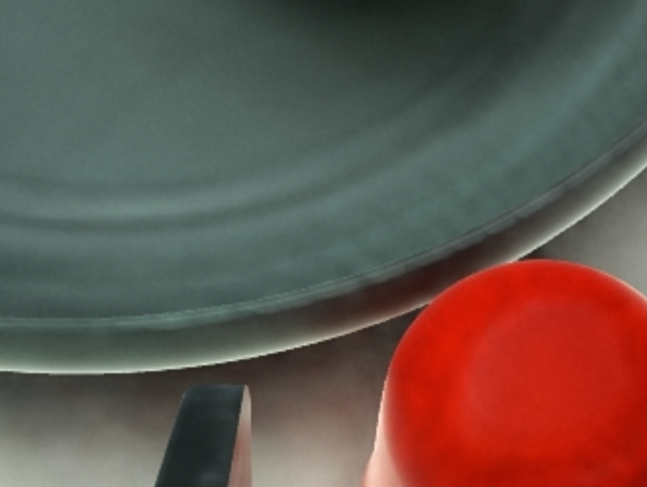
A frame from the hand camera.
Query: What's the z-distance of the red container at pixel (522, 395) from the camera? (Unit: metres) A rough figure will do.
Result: approx. 0.17 metres
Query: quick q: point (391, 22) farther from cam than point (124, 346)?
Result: yes
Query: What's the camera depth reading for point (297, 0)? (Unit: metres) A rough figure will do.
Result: approx. 0.26 metres
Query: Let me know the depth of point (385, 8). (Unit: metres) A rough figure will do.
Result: approx. 0.26 metres
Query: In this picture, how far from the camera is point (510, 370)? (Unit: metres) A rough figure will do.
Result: approx. 0.17 metres
